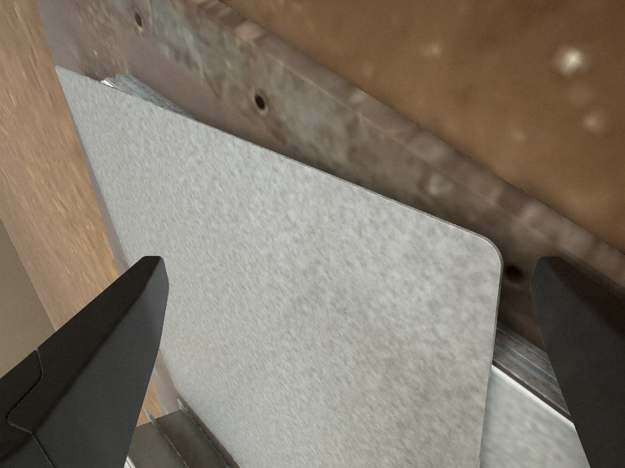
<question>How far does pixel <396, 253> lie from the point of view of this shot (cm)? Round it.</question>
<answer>14 centimetres.</answer>
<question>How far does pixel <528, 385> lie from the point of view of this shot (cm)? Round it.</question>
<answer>13 centimetres.</answer>
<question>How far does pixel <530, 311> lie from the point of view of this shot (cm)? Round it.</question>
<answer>13 centimetres.</answer>
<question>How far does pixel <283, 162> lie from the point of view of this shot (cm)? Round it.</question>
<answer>16 centimetres.</answer>
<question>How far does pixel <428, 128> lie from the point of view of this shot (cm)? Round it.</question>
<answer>15 centimetres.</answer>
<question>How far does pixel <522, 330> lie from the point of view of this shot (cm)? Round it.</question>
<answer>14 centimetres.</answer>
